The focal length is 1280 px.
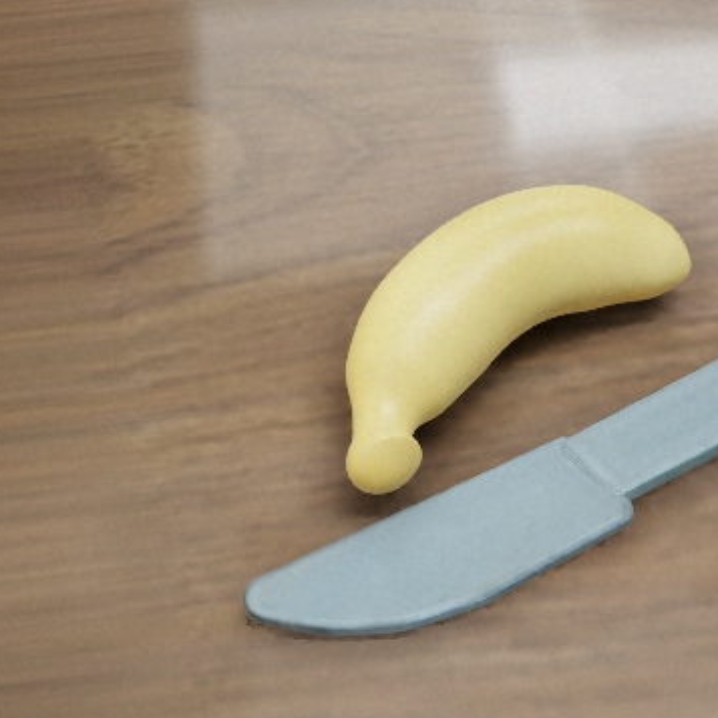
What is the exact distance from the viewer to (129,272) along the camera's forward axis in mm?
216

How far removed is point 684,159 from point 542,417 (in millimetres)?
63

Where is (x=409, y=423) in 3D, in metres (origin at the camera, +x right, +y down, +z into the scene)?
(0.007, 0.009, 0.179)

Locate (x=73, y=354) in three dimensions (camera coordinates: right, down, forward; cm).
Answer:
(-4.5, -0.1, 20.5)

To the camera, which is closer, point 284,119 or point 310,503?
point 310,503

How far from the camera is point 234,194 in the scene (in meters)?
0.23

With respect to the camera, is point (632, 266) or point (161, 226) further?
point (161, 226)

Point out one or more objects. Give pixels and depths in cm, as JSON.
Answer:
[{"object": "light blue knife", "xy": [431, 580], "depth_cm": 17.0}, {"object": "yellow banana", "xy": [499, 262], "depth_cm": 18.4}]

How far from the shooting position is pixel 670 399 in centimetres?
18.5

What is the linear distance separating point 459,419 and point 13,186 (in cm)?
9.5

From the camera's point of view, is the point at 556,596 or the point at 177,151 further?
the point at 177,151

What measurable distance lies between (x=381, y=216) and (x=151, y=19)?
75 millimetres

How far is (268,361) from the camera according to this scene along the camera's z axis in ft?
0.66

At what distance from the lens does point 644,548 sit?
0.574ft

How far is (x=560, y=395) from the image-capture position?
0.19 meters

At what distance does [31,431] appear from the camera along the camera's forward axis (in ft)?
0.64

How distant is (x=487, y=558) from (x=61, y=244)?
3.78 inches

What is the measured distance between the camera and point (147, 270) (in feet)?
0.71
